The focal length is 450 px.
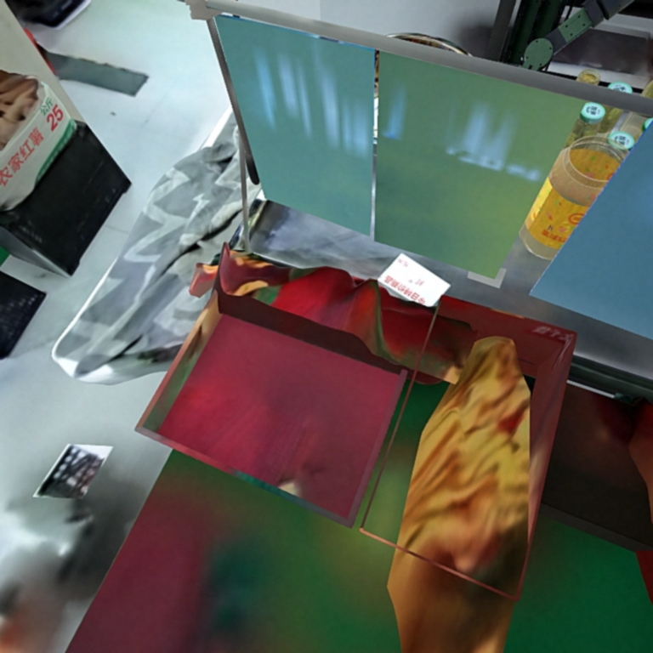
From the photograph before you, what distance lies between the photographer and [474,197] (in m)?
0.630

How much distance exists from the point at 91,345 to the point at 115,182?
1138 mm

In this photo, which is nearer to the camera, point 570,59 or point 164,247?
point 164,247

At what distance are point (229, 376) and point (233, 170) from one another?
88.1 centimetres

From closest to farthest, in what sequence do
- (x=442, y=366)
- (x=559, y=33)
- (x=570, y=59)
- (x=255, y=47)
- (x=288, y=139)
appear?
1. (x=255, y=47)
2. (x=288, y=139)
3. (x=442, y=366)
4. (x=559, y=33)
5. (x=570, y=59)

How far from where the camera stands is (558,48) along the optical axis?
91.6cm

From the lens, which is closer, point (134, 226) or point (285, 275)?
point (285, 275)

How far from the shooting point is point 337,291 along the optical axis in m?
0.877

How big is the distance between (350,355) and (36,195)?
1.547m

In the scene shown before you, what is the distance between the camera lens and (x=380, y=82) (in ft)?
1.774

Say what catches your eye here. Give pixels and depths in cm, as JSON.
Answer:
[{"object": "black plastic crate", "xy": [45, 225], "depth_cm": 180.5}, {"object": "white price card", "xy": [428, 287], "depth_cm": 99.7}]

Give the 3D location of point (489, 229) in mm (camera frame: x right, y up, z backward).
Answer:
(241, 144, -668)

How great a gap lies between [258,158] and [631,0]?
76.9 centimetres

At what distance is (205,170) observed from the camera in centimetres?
151.3

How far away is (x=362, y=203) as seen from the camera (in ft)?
2.471

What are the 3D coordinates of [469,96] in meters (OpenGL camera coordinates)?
(0.160, 0.257, -0.504)

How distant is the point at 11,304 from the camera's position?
180.8cm

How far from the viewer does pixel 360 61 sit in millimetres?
530
